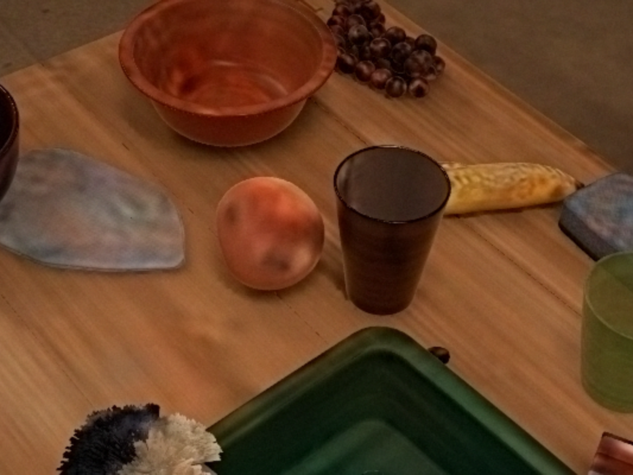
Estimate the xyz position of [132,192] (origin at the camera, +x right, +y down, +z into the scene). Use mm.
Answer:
(-135, -33, 926)

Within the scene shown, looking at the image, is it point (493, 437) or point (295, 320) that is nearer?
point (493, 437)

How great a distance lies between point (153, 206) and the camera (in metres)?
0.916

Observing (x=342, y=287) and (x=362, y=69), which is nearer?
(x=342, y=287)

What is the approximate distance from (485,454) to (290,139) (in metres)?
0.362

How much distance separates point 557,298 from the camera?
0.877 meters

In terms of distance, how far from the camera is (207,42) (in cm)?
102.8

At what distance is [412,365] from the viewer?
2.381ft

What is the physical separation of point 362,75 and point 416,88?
46 millimetres

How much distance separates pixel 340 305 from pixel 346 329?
0.072 ft

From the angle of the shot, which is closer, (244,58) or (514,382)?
(514,382)

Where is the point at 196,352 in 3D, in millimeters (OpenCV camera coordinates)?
(-79, 75, 828)

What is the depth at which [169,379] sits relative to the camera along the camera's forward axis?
811 millimetres

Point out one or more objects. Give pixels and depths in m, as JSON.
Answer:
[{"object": "orange bowl", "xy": [240, 87], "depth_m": 1.023}, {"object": "dark purple grapes", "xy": [425, 63], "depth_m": 1.023}, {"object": "translucent grey slab", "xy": [149, 232], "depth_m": 0.899}, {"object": "dark cup", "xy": [394, 226], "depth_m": 0.778}]

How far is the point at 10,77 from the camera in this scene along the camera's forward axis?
40.60 inches

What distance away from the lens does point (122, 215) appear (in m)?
0.910

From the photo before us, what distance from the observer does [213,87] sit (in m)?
1.022

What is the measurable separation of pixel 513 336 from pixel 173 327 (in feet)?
0.749
